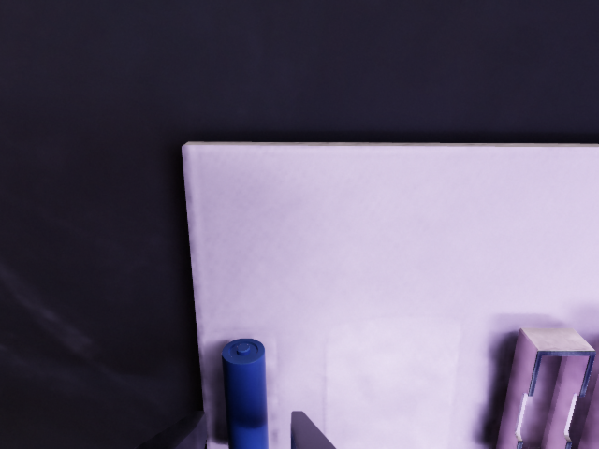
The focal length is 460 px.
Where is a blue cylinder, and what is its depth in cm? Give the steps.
Location: (250, 353)
Opposite edges: (224, 394), (266, 393)
Apparent span = sqrt((266 - 224)^2 + (394 - 393)^2) = 42 px
Real span ≈ 1.4 cm
Distance from the camera = focal length * real span / apparent span = 460 * 1.4 / 42 = 15.3 cm
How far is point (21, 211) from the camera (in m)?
0.150
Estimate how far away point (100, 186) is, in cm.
14.7
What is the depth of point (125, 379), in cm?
17.3
